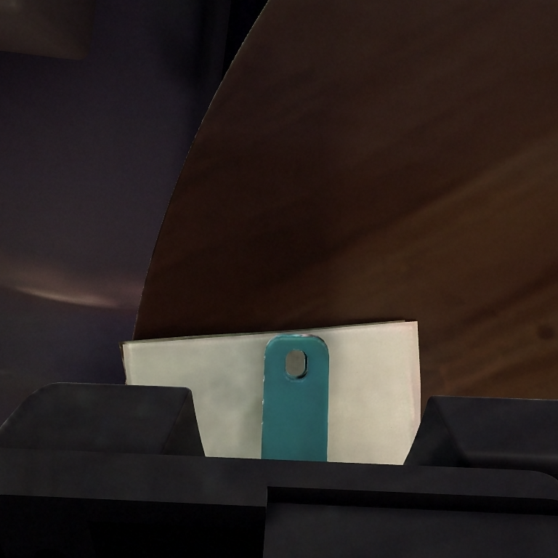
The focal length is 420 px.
Between the teal scoop located at (293,437) and point (390,470), which is at greater depth? Tell me briefly.
The teal scoop located at (293,437) sits farther back.
Check whether the distance from the camera to point (476,37) exceeds 14 in.
No
Could you tell me how far apart point (200,337) and the teal scoop located at (293,437) really are, in inches? Tell me briefly.
They're about 2.3 in apart.
point (391,174) or point (183,71) nearer to camera
Tell me briefly.
Point (391,174) is nearer the lens.
distance from camera to point (133,363), in inches? Tell me briefly.
Somewhere near 7.0 in.
camera to point (200,337) distance pls
Answer in inches. Tell me briefly.
The camera is 6.9 in from point (200,337).
How far apart, point to point, are point (117,306) and point (183,71), in inches? Tell me briefly.
Roughly 19.0 in in a straight line.
